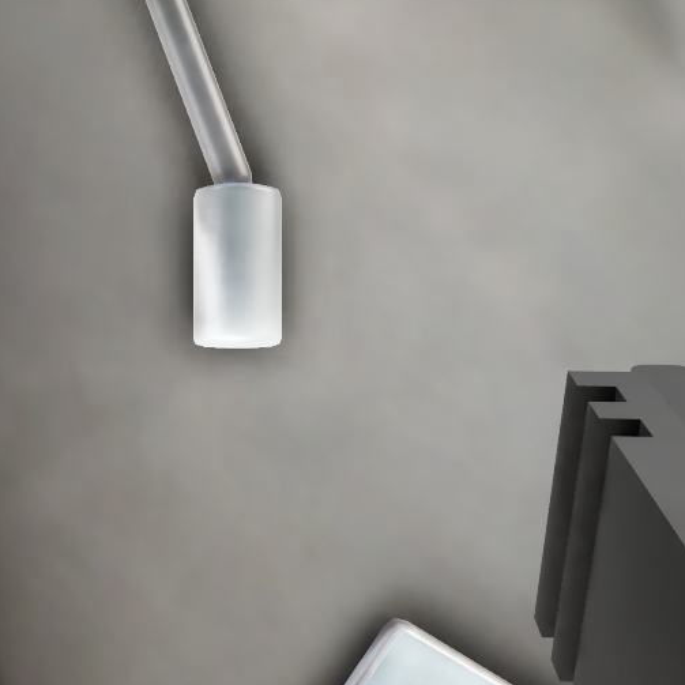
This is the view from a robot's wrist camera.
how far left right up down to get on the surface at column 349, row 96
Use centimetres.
1.3 centimetres to the right and 0.7 centimetres up
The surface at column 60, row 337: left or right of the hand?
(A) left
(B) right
(A)
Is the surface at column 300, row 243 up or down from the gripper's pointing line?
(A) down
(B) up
(A)
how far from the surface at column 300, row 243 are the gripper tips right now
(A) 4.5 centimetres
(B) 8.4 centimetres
(B)
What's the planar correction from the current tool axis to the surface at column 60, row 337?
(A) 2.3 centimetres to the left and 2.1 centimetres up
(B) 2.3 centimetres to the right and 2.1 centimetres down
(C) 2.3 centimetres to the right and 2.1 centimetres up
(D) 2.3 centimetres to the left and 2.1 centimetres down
(D)
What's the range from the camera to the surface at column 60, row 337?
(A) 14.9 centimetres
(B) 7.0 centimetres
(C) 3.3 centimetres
(A)
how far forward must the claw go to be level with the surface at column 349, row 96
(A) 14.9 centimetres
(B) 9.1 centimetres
(B)
